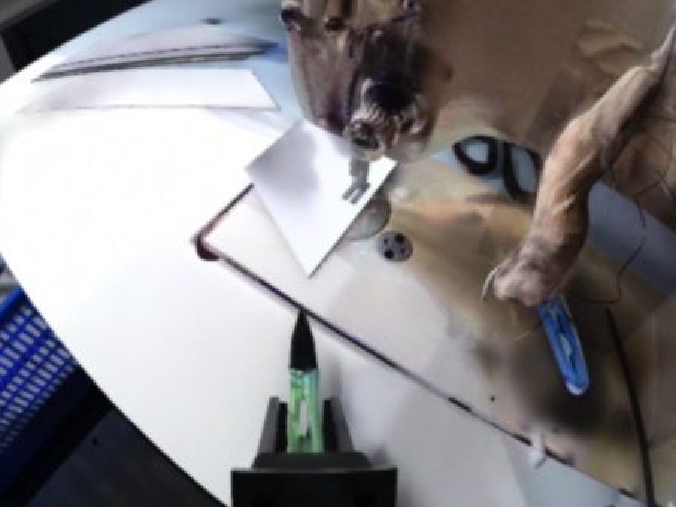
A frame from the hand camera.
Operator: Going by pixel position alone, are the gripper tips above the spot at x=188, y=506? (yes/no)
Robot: yes
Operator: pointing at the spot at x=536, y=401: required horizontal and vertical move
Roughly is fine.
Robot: 14 cm right, 2 cm down
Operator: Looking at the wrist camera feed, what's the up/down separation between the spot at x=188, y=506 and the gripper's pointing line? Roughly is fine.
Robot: 31 cm down
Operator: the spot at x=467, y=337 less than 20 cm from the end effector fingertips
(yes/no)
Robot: yes
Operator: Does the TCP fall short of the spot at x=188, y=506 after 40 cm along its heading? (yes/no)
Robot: no
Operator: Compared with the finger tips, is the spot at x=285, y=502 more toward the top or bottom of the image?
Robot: bottom
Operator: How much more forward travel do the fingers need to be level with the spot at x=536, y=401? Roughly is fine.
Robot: 2 cm
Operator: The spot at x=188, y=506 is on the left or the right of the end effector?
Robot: left
